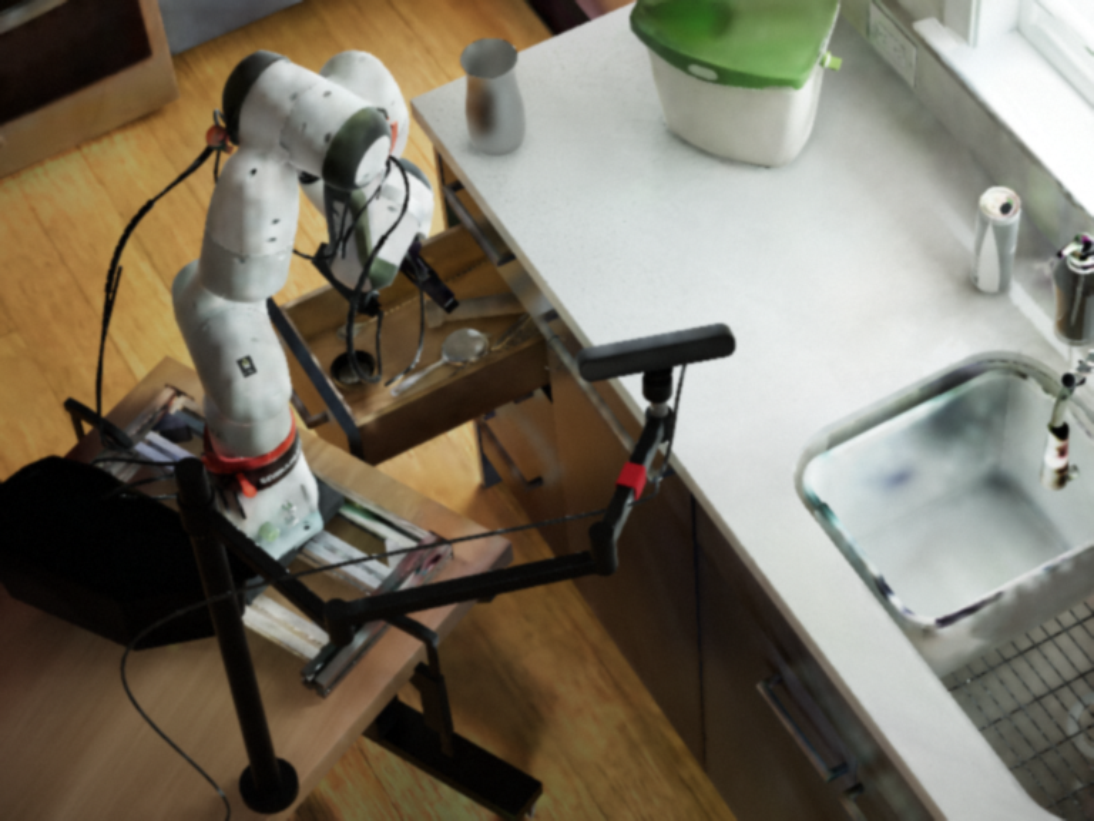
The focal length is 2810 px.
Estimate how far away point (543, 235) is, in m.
3.93
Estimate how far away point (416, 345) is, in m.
4.22
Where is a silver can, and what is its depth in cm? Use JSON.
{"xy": [993, 257], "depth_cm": 374.1}
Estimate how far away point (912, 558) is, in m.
3.82
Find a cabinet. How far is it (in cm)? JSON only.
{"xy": [782, 758], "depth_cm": 389.3}
